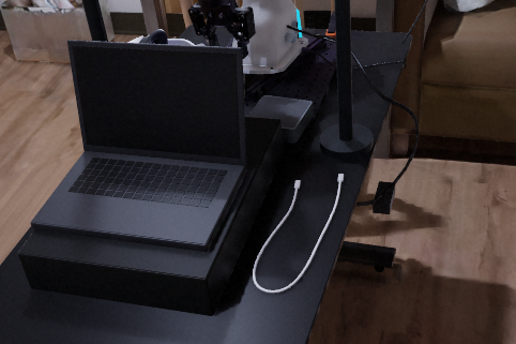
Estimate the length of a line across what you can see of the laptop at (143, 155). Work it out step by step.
Real span: about 35.9 cm
Endpoints: (132, 242), (159, 43)
Apparent span = sqrt((159 - 132)^2 + (242 - 43)^2) = 201 px
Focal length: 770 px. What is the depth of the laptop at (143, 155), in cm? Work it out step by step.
Distance from the camera = focal length * real span / apparent span = 770 * 35.9 / 201 = 137.5 cm
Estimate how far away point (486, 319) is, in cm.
216.5
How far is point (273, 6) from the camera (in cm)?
175.4
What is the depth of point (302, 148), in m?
1.612
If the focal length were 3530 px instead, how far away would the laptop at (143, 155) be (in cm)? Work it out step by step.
Distance from the camera = focal length * real span / apparent span = 3530 * 35.9 / 201 = 630.5 cm
